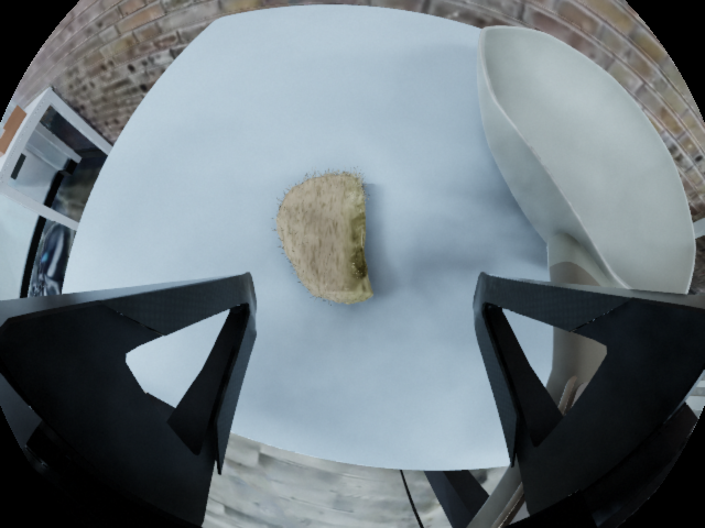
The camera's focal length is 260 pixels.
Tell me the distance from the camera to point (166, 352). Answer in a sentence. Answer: From where the picture was taken, point (166, 352) is about 17.0 cm away.
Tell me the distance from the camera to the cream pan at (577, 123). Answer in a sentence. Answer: From where the picture was taken, the cream pan at (577, 123) is about 21.0 cm away.
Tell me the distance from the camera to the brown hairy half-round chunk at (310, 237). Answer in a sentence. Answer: From where the picture was taken, the brown hairy half-round chunk at (310, 237) is about 15.4 cm away.
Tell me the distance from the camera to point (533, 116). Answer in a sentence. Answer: From where the picture was taken, point (533, 116) is about 21.5 cm away.
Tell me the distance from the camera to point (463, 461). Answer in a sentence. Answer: From where the picture was taken, point (463, 461) is about 14.9 cm away.
